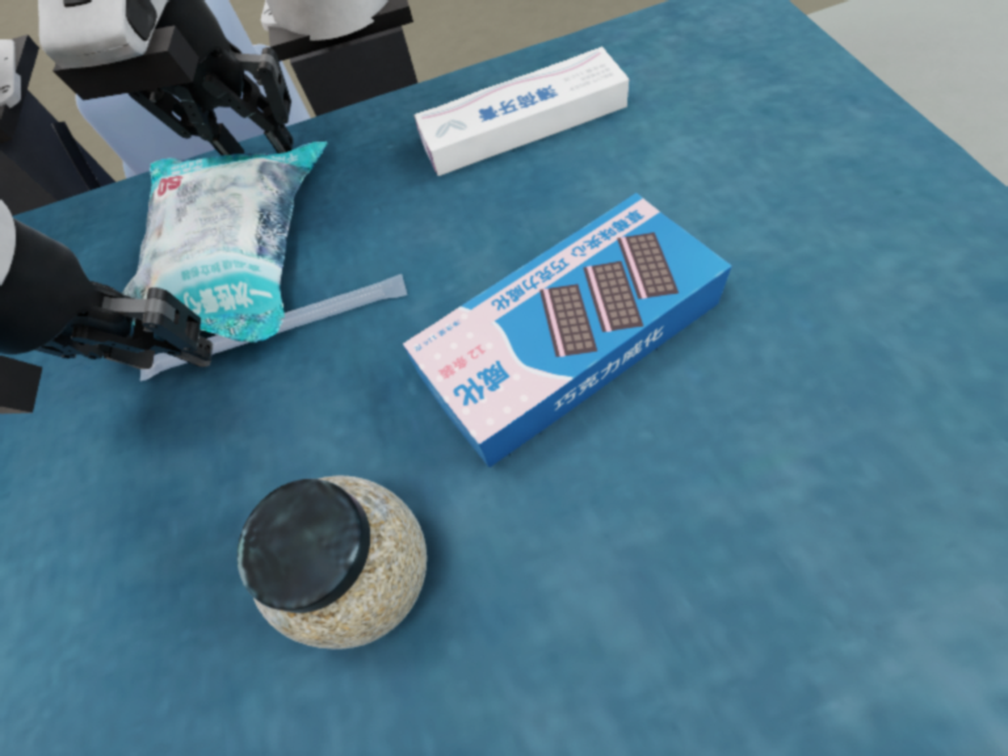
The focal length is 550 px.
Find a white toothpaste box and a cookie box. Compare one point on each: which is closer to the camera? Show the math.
White toothpaste box: pixel (588, 83), depth ≈ 51.7 cm
Cookie box: pixel (511, 352), depth ≈ 37.0 cm
Depths: 37.0 < 51.7
Answer: cookie box
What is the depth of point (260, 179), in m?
0.510
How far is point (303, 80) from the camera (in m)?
0.679
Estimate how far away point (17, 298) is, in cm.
29.7
